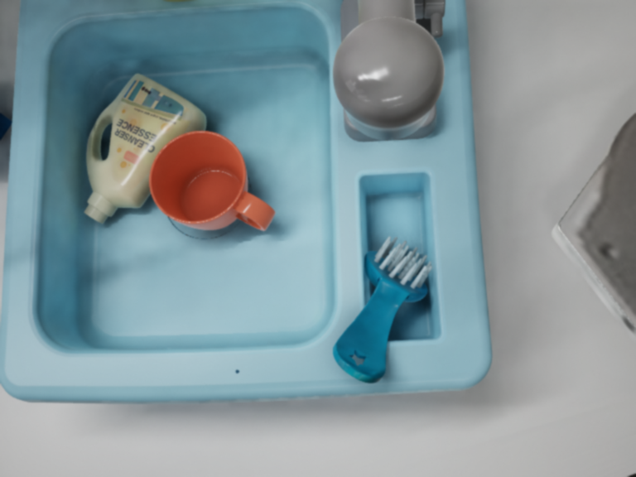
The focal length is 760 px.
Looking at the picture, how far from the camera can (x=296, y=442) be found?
48.0 cm

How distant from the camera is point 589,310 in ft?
1.574

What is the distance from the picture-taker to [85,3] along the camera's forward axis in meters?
0.455

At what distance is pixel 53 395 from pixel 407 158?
0.230 m

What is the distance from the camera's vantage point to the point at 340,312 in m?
0.399

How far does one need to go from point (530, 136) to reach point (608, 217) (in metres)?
0.078

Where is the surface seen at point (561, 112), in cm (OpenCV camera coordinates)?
(16.5, -8.5, 51.1)

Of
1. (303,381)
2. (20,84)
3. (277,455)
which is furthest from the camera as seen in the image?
(277,455)

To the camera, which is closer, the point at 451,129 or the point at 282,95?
the point at 451,129

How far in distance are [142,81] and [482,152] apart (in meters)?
0.227

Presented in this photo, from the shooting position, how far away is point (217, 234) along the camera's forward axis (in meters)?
0.477

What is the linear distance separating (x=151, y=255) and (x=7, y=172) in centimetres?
14.7

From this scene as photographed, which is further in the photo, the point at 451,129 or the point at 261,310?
the point at 261,310

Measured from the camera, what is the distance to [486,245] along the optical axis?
49.6 cm

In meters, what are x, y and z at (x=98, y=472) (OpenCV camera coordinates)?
(-0.141, 0.151, 0.488)

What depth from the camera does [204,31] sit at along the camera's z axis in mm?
468

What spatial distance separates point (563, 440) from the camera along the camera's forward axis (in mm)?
464
